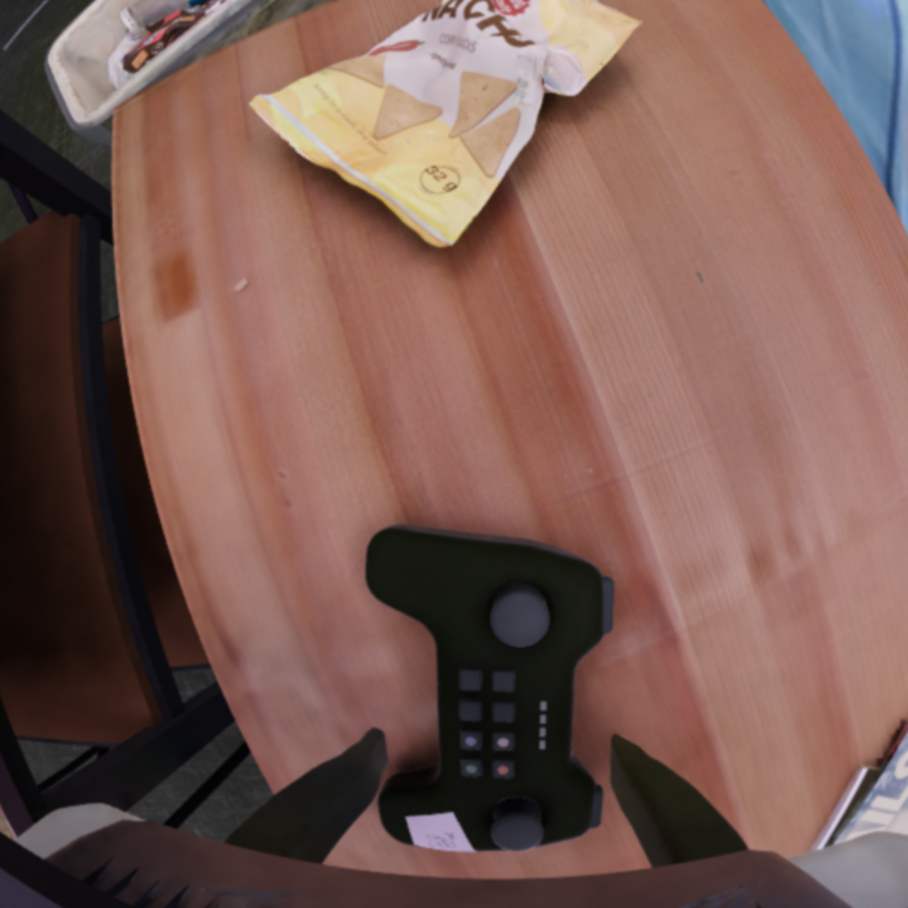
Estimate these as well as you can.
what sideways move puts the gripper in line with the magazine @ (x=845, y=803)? Right 8in.
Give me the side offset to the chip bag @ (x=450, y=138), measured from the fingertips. Left 1in.
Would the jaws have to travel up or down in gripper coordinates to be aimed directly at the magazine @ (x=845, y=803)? Down.
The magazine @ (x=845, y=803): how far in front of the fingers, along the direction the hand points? 2in.
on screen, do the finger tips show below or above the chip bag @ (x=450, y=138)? Below.
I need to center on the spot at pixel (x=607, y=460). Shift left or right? Right.
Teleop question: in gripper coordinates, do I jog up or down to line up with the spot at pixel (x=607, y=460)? Up.
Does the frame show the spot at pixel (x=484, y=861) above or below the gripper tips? Below.
